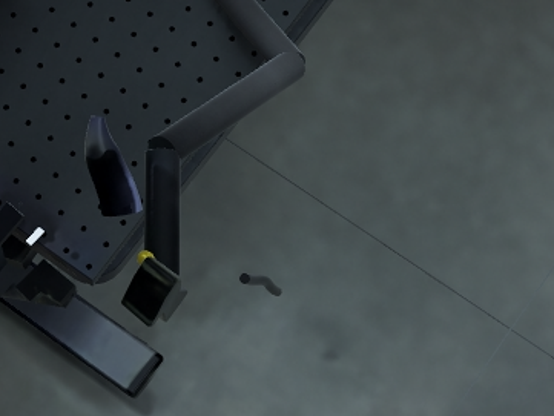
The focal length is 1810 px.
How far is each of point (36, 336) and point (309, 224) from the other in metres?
0.395

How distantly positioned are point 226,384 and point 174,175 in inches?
39.52

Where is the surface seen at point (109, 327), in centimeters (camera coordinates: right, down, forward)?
(-21.2, 15.2, 229.6)

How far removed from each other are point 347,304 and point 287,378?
13.0 centimetres

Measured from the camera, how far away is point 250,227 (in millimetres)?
2453

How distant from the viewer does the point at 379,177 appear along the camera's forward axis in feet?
8.137

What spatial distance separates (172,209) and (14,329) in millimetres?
1044

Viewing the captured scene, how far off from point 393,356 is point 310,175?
0.910 feet

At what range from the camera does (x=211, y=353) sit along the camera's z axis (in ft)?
7.855

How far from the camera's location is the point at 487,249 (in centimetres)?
244.9

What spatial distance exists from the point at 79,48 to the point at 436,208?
913 millimetres

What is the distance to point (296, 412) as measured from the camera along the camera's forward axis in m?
2.371

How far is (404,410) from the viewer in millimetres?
2374

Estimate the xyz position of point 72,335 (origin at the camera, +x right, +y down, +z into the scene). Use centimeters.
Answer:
(-25.8, 16.1, 229.1)

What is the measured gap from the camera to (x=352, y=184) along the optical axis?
2476mm

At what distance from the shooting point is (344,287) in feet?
7.964

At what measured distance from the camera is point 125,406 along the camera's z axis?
2.369 metres

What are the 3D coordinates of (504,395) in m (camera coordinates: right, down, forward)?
(0.301, 0.248, 2.383)
